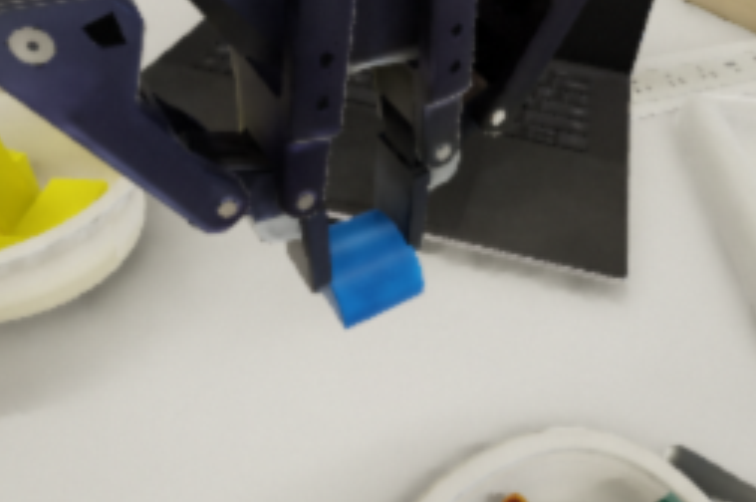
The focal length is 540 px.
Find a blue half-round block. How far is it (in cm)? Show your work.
Location: (363, 249)
Endpoints: (345, 221), (386, 310)
Size in the image = √((386 − 345)² + (310 − 221)²) = 98 px
Actual size ≈ 3.2 cm
Depth = focal length × actual size / size in the image = 540 × 3.2 / 98 = 17.6 cm
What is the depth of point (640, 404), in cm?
26.3
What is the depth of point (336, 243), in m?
0.173
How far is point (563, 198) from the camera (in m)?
0.335
